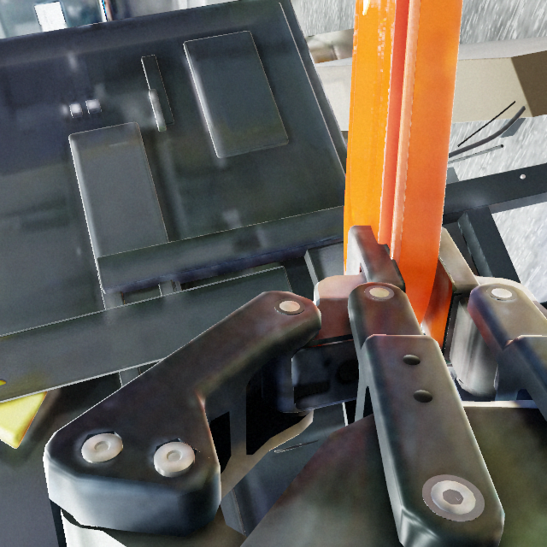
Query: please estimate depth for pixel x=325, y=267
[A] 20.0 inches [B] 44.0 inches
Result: B
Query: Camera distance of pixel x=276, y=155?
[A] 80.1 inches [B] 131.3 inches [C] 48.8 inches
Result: C
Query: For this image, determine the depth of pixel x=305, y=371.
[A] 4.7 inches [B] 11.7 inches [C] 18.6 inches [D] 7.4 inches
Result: A
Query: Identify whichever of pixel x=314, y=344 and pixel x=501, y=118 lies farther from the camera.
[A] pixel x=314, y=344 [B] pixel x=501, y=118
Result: B
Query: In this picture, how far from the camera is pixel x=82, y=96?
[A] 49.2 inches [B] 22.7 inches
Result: A
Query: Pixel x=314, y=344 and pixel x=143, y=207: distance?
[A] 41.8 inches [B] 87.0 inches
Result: A
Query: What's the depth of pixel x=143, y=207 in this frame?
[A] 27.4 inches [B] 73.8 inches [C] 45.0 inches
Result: C
